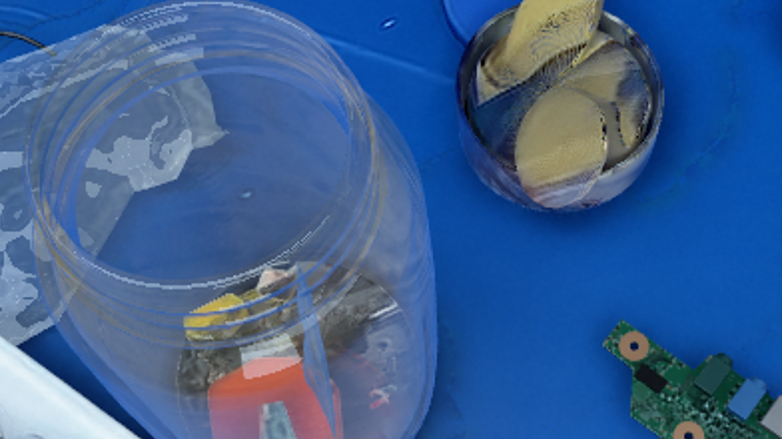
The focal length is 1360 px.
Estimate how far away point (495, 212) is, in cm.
39.6
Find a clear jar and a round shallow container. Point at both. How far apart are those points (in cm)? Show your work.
Clear jar: pixel (160, 228), depth: about 33.1 cm
Round shallow container: pixel (563, 104), depth: about 38.1 cm
Difference across the image: about 10.5 cm
Depth difference = 38.1 - 33.1 = 5.0 cm
Straight-line distance = sqrt(difference across the image^2 + depth difference^2) = sqrt(10.5^2 + 5.0^2) = 11.6 cm
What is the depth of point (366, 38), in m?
0.42
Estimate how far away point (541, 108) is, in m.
0.38
